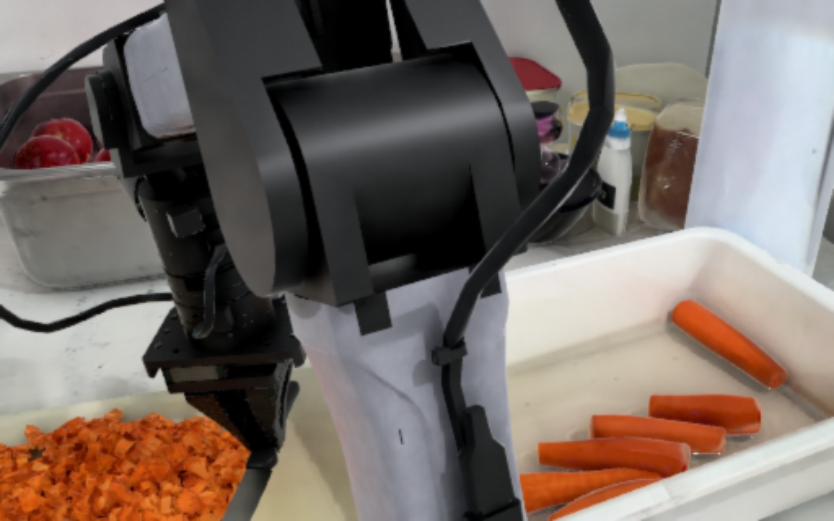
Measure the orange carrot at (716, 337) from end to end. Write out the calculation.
Real span ≈ 12.0 cm
Endpoints: (674, 309), (784, 383)
Span in pixels = sqrt((784 - 674)^2 + (383 - 309)^2) = 133 px
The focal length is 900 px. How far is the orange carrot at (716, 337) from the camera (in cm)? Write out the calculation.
Depth = focal length * real span / span in pixels = 900 * 12.0 / 133 = 81.2 cm
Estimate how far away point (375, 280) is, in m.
0.29
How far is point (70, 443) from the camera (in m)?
0.69
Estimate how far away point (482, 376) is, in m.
0.29
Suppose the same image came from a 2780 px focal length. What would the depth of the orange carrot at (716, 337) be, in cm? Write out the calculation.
Depth = focal length * real span / span in pixels = 2780 * 12.0 / 133 = 250.8 cm
